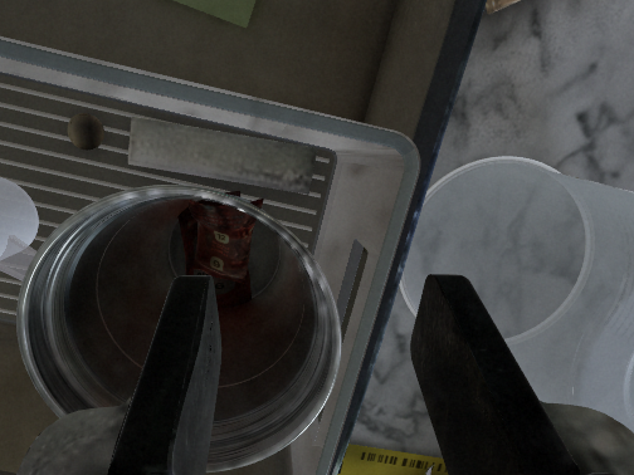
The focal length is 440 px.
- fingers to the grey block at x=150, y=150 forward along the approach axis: 14.9 centimetres
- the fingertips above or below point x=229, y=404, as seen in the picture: Above
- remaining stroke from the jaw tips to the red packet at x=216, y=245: 11.7 centimetres
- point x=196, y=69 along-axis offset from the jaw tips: 18.2 centimetres
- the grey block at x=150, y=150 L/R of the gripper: Left
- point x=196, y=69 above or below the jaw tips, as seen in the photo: Above
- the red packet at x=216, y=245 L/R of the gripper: Left
